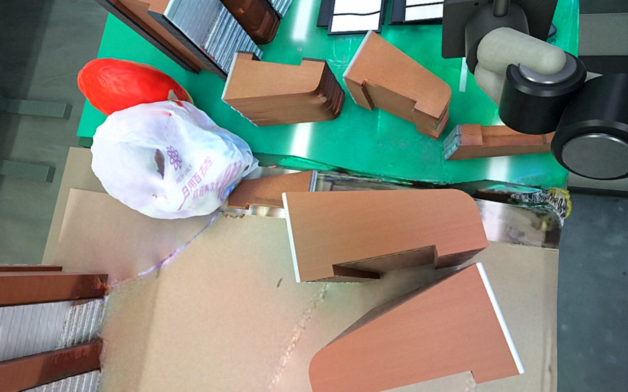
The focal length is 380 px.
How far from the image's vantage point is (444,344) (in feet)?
0.92

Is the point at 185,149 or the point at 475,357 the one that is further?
the point at 185,149

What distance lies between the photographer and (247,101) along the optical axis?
603 millimetres

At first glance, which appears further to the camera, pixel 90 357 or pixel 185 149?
pixel 90 357

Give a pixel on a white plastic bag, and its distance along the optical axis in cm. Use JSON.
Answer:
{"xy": [158, 137], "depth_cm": 58.5}

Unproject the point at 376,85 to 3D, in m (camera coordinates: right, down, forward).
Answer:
(0.089, -0.160, 0.551)

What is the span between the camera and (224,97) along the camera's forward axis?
0.60 metres

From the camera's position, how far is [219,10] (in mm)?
603

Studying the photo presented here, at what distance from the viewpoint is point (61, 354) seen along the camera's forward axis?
2.102ft

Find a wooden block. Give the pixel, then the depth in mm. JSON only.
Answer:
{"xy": [405, 80], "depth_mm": 534}

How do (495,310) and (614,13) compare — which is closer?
(495,310)

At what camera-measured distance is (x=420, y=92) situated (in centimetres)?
52.5

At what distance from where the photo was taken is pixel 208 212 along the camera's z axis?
66.5cm

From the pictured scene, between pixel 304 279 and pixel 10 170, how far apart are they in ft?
6.67

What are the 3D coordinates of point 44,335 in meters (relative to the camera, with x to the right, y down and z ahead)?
(-0.447, 0.232, 0.635)

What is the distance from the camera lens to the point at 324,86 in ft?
1.90

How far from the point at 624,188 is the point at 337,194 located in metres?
0.98

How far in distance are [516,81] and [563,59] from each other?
0.113 feet

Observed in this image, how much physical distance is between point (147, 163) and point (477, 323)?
0.48 metres

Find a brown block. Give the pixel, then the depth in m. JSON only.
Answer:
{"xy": [330, 239], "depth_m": 0.320}
